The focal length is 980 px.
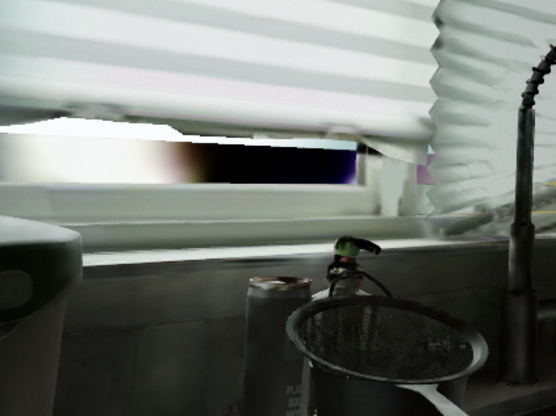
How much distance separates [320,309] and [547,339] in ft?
3.160

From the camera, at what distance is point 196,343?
951 mm

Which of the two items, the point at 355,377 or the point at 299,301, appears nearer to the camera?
the point at 355,377

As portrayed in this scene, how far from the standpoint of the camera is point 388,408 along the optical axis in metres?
0.441

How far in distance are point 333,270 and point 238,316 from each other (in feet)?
0.349

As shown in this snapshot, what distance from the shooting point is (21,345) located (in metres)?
0.490

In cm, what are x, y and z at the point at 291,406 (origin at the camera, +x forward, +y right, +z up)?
(85.5, 1.2, -17.4)

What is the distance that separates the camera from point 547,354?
1.390 m

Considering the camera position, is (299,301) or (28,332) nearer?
(28,332)

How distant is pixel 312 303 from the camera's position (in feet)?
1.662

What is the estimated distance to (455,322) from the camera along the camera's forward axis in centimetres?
50.2

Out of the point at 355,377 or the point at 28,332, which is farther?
the point at 28,332

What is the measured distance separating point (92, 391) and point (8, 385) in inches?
15.72

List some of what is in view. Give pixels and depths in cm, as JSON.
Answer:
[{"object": "beverage can", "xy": [283, 396], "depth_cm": 85.2}, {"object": "soap bottle", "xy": [346, 260], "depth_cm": 98.5}]

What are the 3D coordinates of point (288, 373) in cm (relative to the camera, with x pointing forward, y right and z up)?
(85.2, 0.9, -14.5)

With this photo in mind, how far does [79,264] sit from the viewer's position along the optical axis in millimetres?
563

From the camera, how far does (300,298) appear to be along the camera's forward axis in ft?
2.805

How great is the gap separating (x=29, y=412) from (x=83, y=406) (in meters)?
0.362
